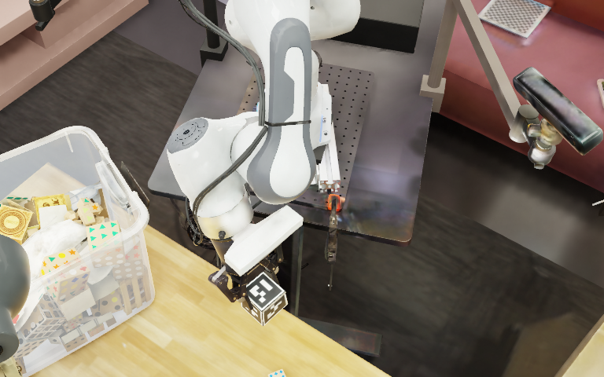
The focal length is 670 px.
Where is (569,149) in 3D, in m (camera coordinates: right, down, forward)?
(0.893, -0.130, 2.229)

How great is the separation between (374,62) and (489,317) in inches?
37.48

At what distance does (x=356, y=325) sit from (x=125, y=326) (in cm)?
98.7

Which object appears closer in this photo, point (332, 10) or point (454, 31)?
point (332, 10)

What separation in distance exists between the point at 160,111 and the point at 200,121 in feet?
5.873

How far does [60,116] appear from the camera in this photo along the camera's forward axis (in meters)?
2.664

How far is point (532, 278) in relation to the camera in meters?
2.269

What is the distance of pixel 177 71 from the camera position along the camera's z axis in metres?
2.852

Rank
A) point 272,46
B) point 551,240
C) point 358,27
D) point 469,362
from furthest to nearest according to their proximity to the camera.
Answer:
point 551,240
point 469,362
point 358,27
point 272,46

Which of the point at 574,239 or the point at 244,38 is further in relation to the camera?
the point at 574,239

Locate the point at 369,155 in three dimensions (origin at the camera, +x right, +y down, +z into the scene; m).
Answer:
(0.158, -0.077, 1.570)

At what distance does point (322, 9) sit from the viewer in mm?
1193

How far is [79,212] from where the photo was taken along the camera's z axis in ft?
4.007

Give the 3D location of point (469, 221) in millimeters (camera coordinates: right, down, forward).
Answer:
(604, 118, 2410)

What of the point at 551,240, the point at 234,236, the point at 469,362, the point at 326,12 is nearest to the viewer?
the point at 234,236

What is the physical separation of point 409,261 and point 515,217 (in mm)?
455

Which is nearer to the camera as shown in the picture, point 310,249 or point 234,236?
point 234,236

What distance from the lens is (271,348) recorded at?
1.300m

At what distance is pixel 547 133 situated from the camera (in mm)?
1077

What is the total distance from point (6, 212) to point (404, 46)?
107.1 centimetres

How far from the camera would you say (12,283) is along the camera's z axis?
0.914 m

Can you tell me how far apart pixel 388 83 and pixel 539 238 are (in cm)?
100.8

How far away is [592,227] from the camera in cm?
241.2
